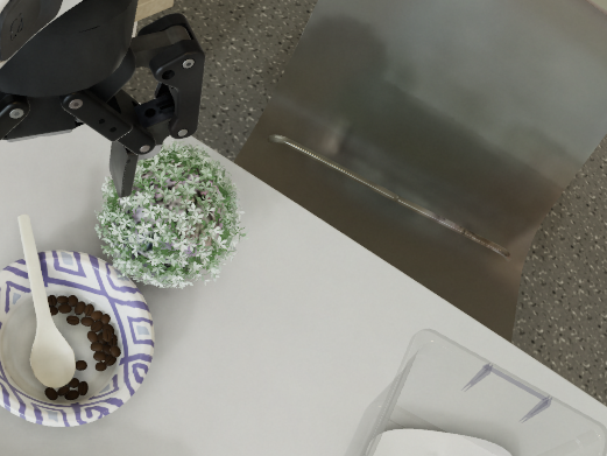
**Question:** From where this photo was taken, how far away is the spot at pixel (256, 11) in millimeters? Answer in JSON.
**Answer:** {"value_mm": 1829}

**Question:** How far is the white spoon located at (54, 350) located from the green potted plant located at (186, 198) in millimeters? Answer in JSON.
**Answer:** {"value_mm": 170}

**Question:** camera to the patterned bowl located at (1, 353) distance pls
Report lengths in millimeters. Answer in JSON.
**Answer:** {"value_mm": 588}

